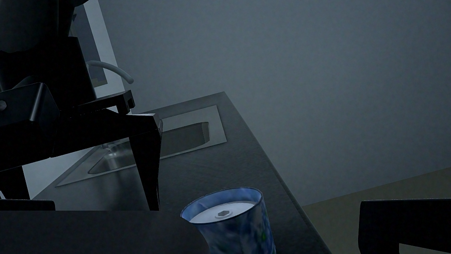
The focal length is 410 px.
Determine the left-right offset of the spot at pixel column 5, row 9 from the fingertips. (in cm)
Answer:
12.6 to the left
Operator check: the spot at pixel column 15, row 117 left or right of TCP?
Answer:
left
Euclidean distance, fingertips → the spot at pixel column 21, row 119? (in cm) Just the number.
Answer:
11.3
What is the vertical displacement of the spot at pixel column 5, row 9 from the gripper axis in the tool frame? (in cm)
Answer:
7.3 up
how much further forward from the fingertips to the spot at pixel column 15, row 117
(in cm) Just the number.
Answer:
7.2
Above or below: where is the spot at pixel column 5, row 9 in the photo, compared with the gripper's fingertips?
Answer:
above
